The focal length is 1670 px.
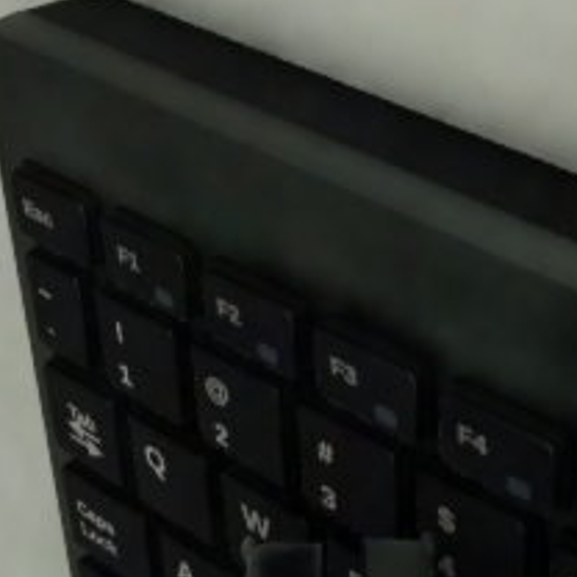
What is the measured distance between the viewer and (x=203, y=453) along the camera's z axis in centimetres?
22.1

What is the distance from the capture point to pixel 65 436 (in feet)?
0.81

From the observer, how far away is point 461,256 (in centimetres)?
17.0

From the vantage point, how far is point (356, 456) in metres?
0.20

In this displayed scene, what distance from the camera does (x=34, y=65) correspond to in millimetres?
212

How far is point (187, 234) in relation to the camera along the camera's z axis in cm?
20.4

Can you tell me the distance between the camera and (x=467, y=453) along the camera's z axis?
0.18 metres

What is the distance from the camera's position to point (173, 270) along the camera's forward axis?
20.5 cm

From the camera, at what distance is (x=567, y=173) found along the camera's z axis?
0.18 m
